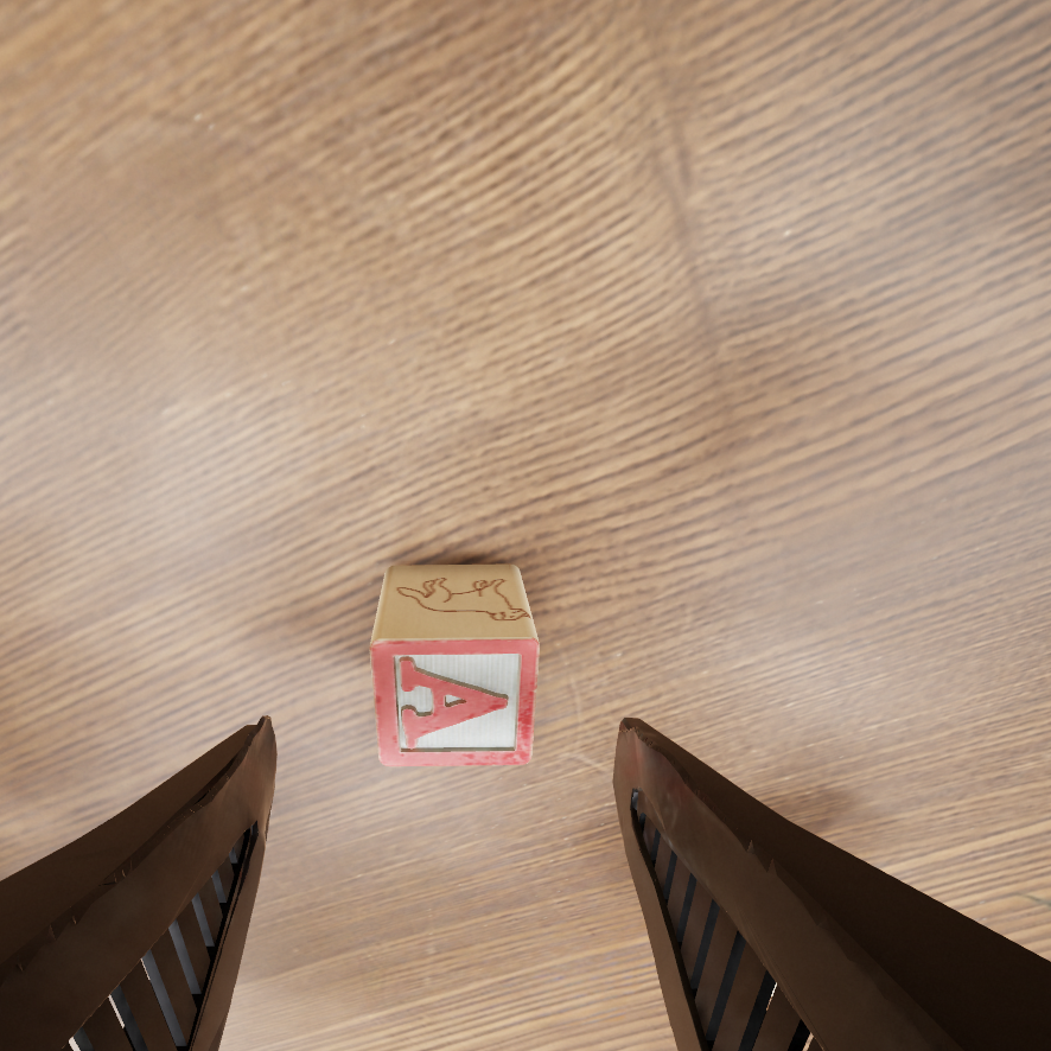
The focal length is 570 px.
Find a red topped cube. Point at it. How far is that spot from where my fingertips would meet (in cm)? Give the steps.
Where the fingertips would meet: pixel (442, 748), depth ≈ 9.7 cm
Red topped cube: pixel (471, 700), depth ≈ 10.4 cm
Ahead = object depth - fingertip depth = 10.4 - 9.7 = 0.7 cm
Right of the fingertips ≈ 0.5 cm
Down from the fingertips ≈ -0.6 cm
Distance = √(ahead² + right² + down²) = √(0.7² + 0.5² + (-0.6)²) = 1.0 cm
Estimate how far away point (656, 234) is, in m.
0.10
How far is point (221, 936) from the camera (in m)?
0.08
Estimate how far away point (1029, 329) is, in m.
0.10
